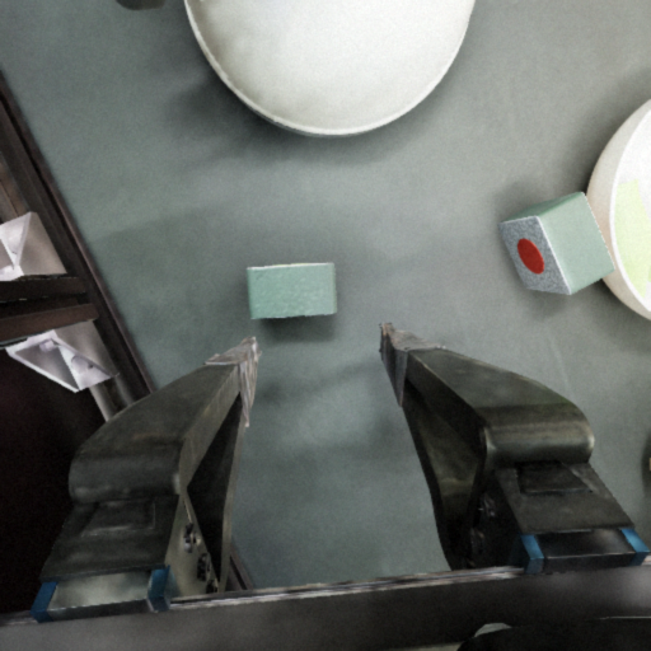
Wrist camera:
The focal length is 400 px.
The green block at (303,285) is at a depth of 7 inches.
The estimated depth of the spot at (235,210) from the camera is 8 inches.
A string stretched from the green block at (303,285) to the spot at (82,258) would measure 4 inches.
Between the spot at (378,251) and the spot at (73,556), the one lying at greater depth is the spot at (378,251).
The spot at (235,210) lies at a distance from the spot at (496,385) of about 6 inches.
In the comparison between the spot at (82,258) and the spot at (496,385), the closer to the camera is the spot at (496,385).
